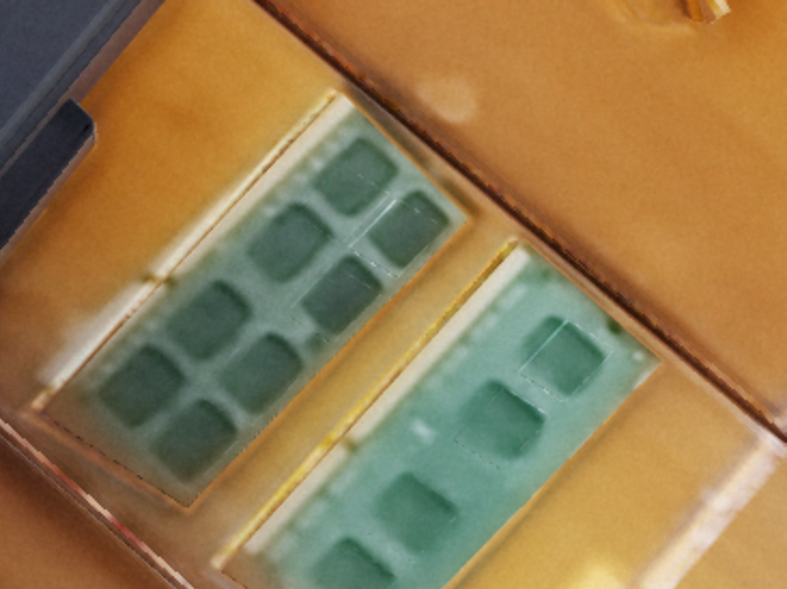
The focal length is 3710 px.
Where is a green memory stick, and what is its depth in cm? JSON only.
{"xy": [312, 231], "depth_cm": 59.3}
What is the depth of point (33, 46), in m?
0.581
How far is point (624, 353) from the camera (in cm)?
58.8
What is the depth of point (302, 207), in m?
0.594
